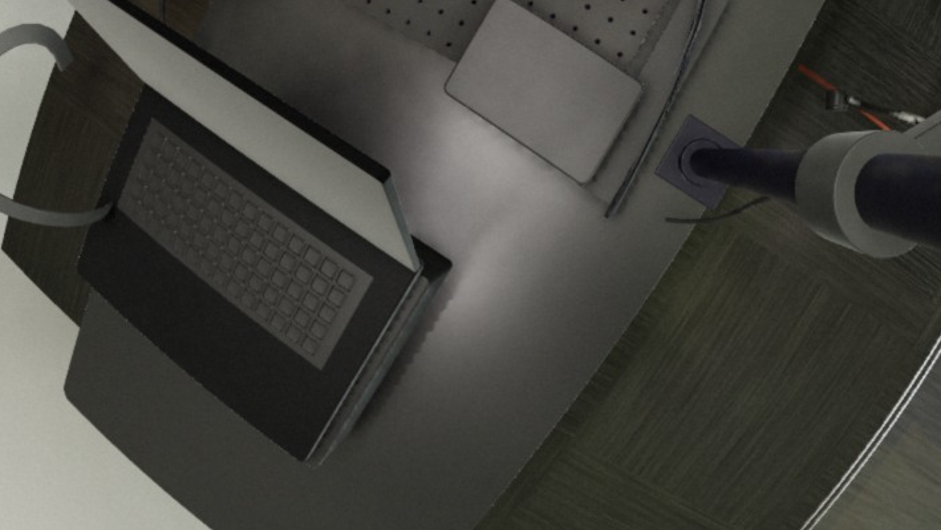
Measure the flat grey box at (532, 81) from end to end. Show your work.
Real span ≈ 16.2 cm
Endpoints: (470, 39), (615, 136)
Span in pixels = √((615 - 470)² + (136 - 39)²) = 174 px
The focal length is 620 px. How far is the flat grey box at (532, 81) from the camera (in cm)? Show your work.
Distance from the camera = focal length · real span / span in pixels = 620 · 16.2 / 174 = 57.7 cm
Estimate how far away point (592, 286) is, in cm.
61.2
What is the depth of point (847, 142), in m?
0.193
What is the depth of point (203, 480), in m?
0.742
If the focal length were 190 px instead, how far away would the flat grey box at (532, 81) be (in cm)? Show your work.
Distance from the camera = focal length · real span / span in pixels = 190 · 16.2 / 174 = 17.7 cm
